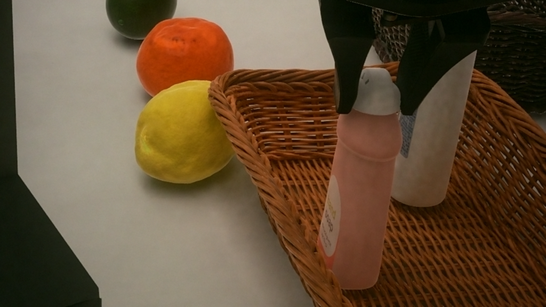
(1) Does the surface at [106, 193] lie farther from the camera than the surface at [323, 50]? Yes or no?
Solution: No
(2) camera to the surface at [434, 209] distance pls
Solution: Around 0.661 m
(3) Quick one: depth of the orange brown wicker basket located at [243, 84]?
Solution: Around 0.673 m
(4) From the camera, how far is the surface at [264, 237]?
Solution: Around 0.644 m
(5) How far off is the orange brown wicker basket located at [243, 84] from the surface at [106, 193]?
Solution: Around 0.115 m
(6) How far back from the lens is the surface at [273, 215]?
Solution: Around 0.535 m
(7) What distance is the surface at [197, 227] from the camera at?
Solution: Around 0.649 m
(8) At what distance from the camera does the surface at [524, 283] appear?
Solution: Around 0.598 m
